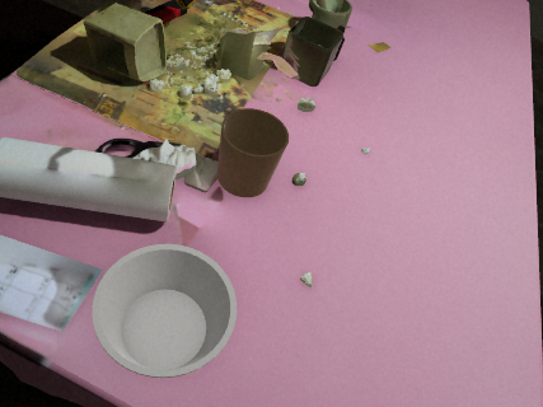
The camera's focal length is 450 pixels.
- Roughly how much farther back than the grey-green square container at pixel (x=130, y=46) is the dark square container at pixel (x=314, y=54)? Measure in cm. Just the number.
= 11.6
- How far from the camera would you say the white paper towel roll at pixel (x=22, y=178) is? Measure in cm. Just the number.
= 46.6
- Which is closer to the camera if you compare the white tub at pixel (x=136, y=307) and the surface at (x=190, y=134)?
= white tub at pixel (x=136, y=307)
- The brown cup at pixel (x=253, y=136) — depth? Measure in cm. Just the number.
= 60.2
- Depth reading at the surface at (x=36, y=188)? Measure in cm. Just the number.
= 47.2
- Is the gap between the camera and the surface at (x=188, y=324) smaller than 20 centimetres? True or false?
= false
- Which is further off, the surface at (x=275, y=47) or the surface at (x=120, y=305)?
= surface at (x=275, y=47)
- I'm wondering how far the white tub at pixel (x=136, y=307) is from the white paper towel roll at pixel (x=22, y=178). Measure in cm. Just the number.
= 18.3
